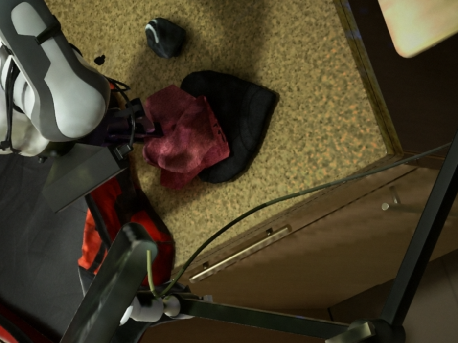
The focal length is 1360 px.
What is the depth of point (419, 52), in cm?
173.6
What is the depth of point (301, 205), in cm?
184.7
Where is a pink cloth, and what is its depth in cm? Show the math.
Position in the image: (180, 118)
Edges: (157, 91), (198, 173)
Size in pixels = sqrt((198 - 157)**2 + (173 - 91)**2) = 92 px
Physical size ~ 13.0 cm
Depth = focal length * physical size / size in pixels = 1360 * 13.0 / 92 = 192.2 cm
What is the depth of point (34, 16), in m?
1.480
